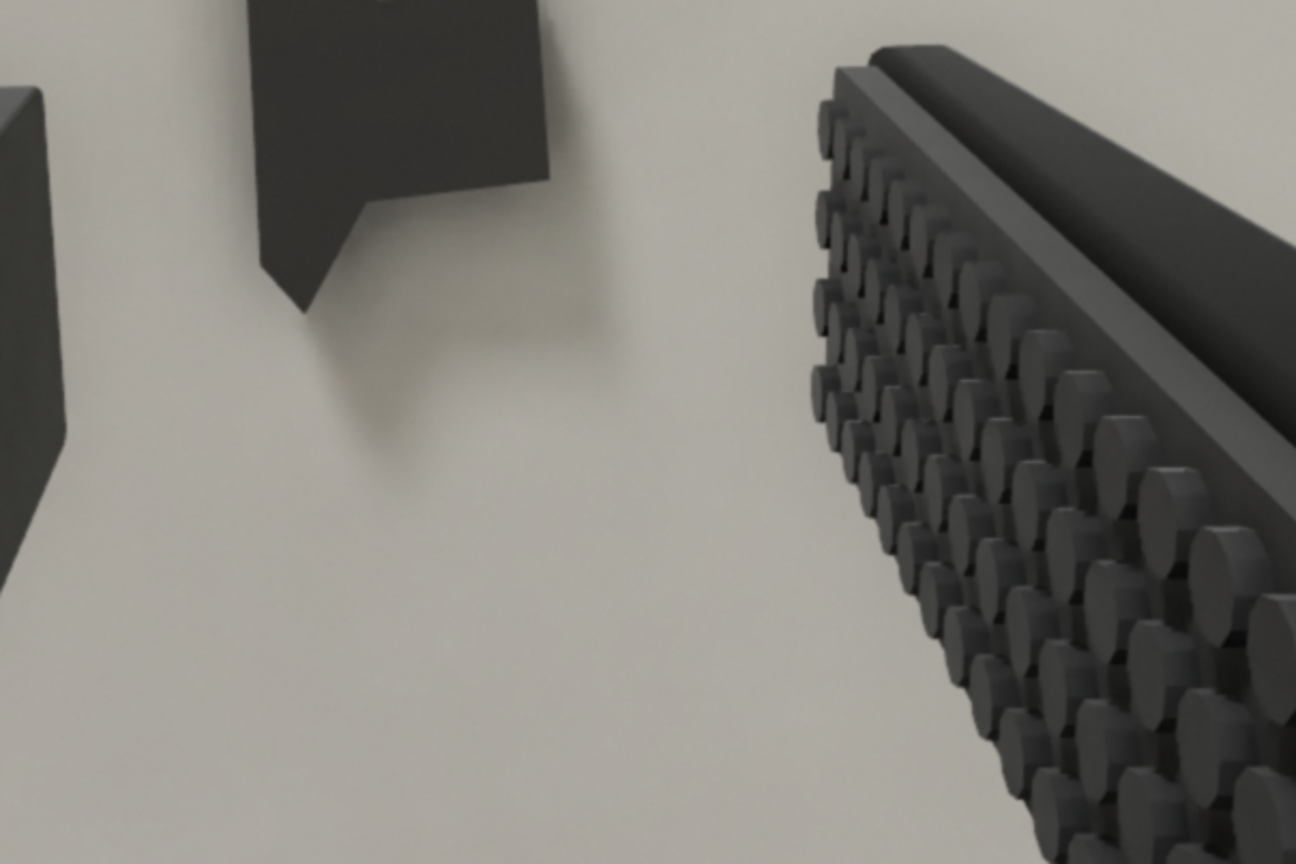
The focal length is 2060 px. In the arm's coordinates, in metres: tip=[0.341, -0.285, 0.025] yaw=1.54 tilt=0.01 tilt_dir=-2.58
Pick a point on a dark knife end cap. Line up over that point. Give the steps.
Dark knife end cap: at (361, 88)
Where the gripper would land: (426, 88)
Gap right in the image ≈ -0.005 m
Gap up in the image ≈ 0.000 m
Image right, in the arm's axes = (cos(yaw), sin(yaw)) = (cos(1.54), sin(1.54)) = (0.031, 1.000)
Image up, in the arm's axes = (-sin(yaw), cos(yaw)) = (-1.000, 0.031)
Move = gap right × image right + gap up × image up = -0.005 × (0.031, 1.000) + 0.000 × (-1.000, 0.031) = (0.000, -0.005) m
Target = tip + move = (0.341, -0.285) + (0.000, -0.005) = (0.341, -0.290) m
Length of the move = √(0.000² + (-0.005)²) = 0.005 m
Lined up before the move (within 0.02 m)? 0.005 < 0.02, so yes
